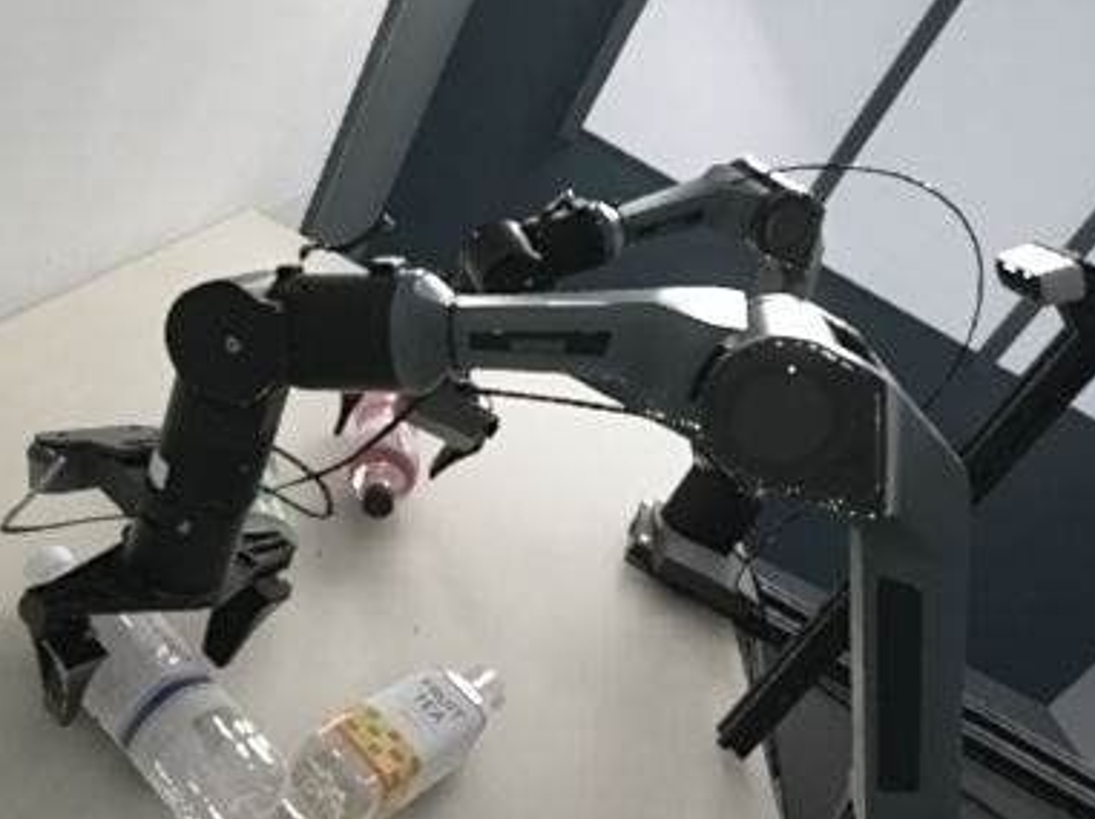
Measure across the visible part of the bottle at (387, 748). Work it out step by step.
Physical span ≈ 7.1 cm
Endpoints: (356, 706), (420, 793)
Span in pixels = √((420 - 356)² + (793 - 706)²) = 108 px
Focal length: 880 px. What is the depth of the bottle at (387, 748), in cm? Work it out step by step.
Depth = focal length · physical span / span in pixels = 880 · 7.1 / 108 = 57.9 cm
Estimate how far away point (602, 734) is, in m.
0.748
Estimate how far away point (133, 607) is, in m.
0.454
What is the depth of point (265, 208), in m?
1.528
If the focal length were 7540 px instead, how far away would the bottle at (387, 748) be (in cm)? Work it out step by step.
Depth = focal length · physical span / span in pixels = 7540 · 7.1 / 108 = 495.7 cm
